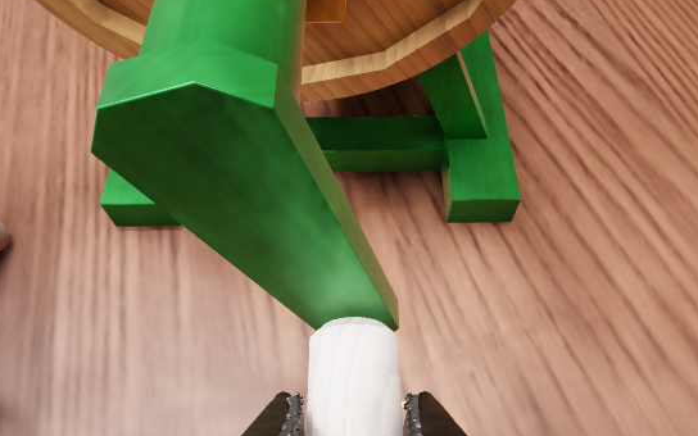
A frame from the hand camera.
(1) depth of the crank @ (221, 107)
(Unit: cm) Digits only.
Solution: 5.0
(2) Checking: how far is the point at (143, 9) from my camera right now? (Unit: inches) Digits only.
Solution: 4.8
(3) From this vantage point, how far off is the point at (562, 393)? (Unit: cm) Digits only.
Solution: 15.7
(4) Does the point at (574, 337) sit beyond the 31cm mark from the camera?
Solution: No
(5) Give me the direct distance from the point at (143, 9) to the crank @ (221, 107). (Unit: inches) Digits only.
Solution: 3.4
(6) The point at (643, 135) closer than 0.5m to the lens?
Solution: Yes
